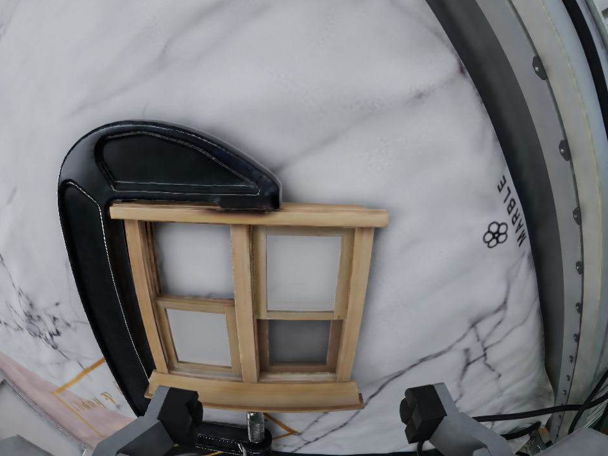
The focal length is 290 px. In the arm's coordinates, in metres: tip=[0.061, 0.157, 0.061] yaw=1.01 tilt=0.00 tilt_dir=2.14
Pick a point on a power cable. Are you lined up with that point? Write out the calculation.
Power cable: at (553, 408)
Where the gripper would land: (299, 297)
Gap right in the image ≈ 0.248 m
Gap up in the image ≈ -0.134 m
Image right, in the arm's axes = (cos(yaw), sin(yaw)) = (cos(1.01), sin(1.01)) = (0.532, 0.847)
Image up, in the arm's axes = (-sin(yaw), cos(yaw)) = (-0.847, 0.532)
Move = gap right × image right + gap up × image up = 0.248 × (0.532, 0.847) + (-0.134) × (-0.847, 0.532) = (0.245, 0.139) m
Goal = tip + move = (0.061, 0.157) + (0.245, 0.139) = (0.306, 0.296) m
Distance to move = √(0.245² + 0.139²) = 0.282 m
Lined up (within 0.02 m)? 0.282 ≥ 0.02, so no
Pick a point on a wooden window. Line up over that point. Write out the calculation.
Wooden window: at (281, 369)
Where the gripper would land: (299, 297)
Gap right in the image ≈ -0.011 m
Gap up in the image ≈ -0.063 m
Image right, in the arm's axes = (cos(yaw), sin(yaw)) = (cos(1.01), sin(1.01)) = (0.532, 0.847)
Image up, in the arm's axes = (-sin(yaw), cos(yaw)) = (-0.847, 0.532)
Move = gap right × image right + gap up × image up = -0.011 × (0.532, 0.847) + (-0.063) × (-0.847, 0.532) = (0.048, -0.043) m
Goal = tip + move = (0.061, 0.157) + (0.048, -0.043) = (0.109, 0.114) m
Distance to move = √(0.048² + (-0.043)²) = 0.064 m
Lined up already (within 0.02 m)? 0.064 ≥ 0.02, so no
